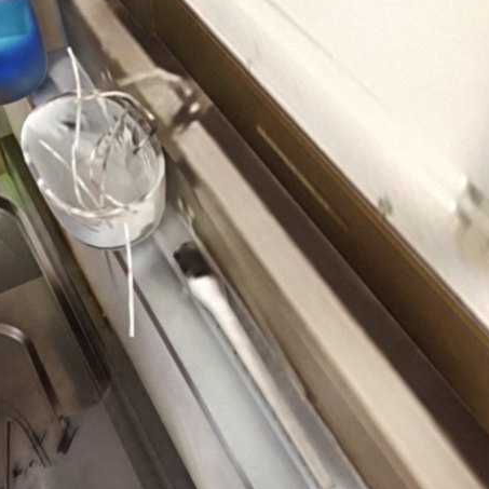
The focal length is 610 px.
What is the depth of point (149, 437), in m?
0.450
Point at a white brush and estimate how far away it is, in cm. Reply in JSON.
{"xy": [212, 297], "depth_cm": 28.3}
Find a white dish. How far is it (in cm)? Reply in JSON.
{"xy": [116, 153], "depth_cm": 34.3}
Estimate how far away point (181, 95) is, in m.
0.320
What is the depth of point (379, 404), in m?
0.219
